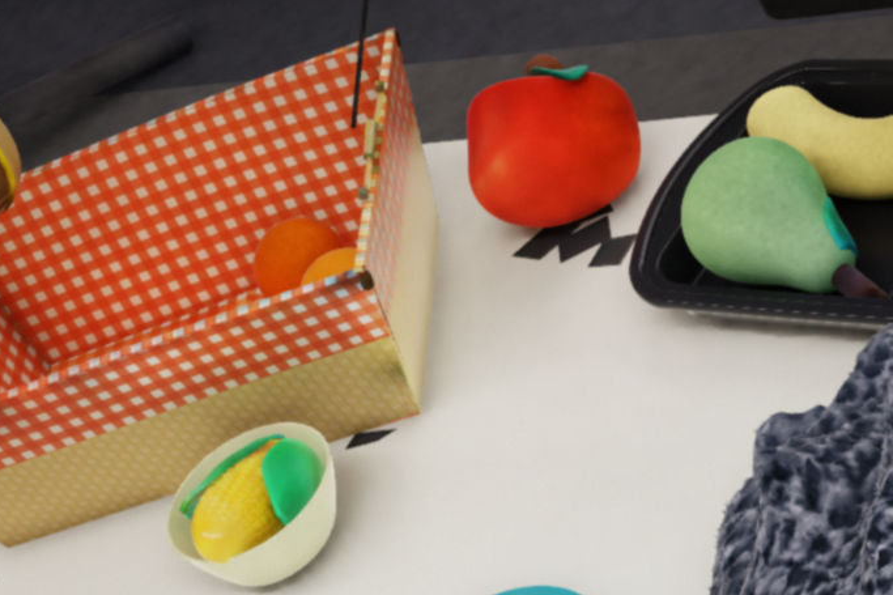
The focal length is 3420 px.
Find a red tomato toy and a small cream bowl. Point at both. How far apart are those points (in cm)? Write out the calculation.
Red tomato toy: pixel (558, 120), depth ≈ 154.2 cm
Small cream bowl: pixel (301, 543), depth ≈ 146.8 cm
Offset across the image ≈ 21.8 cm
Depth offset = 154.2 - 146.8 = 7.4 cm
Total distance = √(offset across the image² + depth offset²) = √(21.8² + 7.4²) = 23.0 cm
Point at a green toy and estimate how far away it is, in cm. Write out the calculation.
Location: (748, 181)
Edges: (715, 274), (834, 206)
Apparent size = √((834 - 715)² + (274 - 206)²) = 137 px
True size ≈ 5.9 cm
Depth = focal length × true size / apparent size = 3420 × 5.9 / 137 = 147.3 cm
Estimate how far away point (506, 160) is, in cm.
154.6
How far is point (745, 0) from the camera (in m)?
3.13
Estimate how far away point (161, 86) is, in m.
3.54
